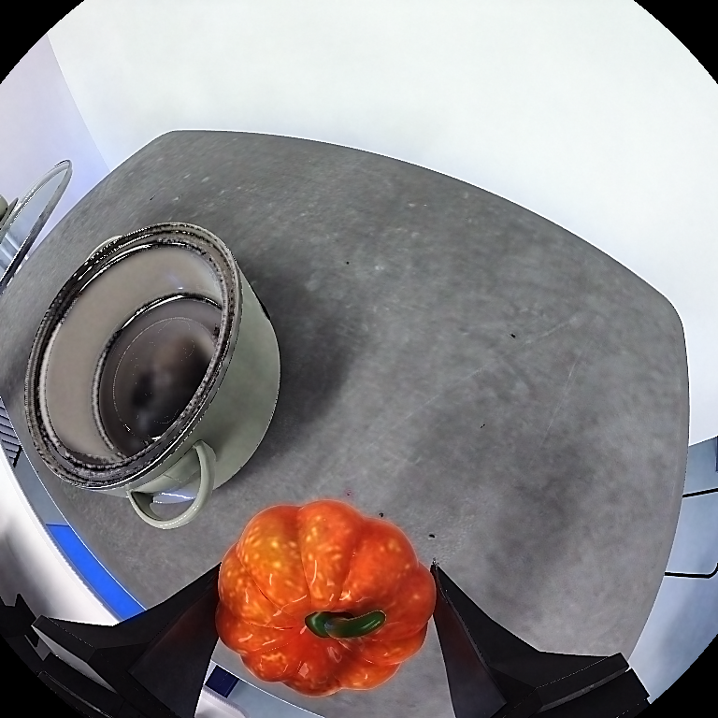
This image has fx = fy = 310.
[request] Depth of the orange pumpkin at (370, 603) from the viewer?
[reply] 7.2 centimeters
[request] What distance separates the orange pumpkin at (370, 603) from the green pot at (146, 406)?
[reply] 27.5 centimeters
[request] Range to point (134, 312)?
[reply] 29.1 centimeters
[request] Out of point (508, 299) and the green pot at (146, 406), which one is the farther away?
[reply] Point (508, 299)
[request] whether point (421, 668) is farther from the viewer than point (114, 380)
(Y/N)
[reply] N
[request] At what distance from the camera does point (624, 131) appear?
[reply] 23.8 centimeters
[request] Tell me the distance from the viewpoint to point (444, 368).
[reply] 32.2 centimeters
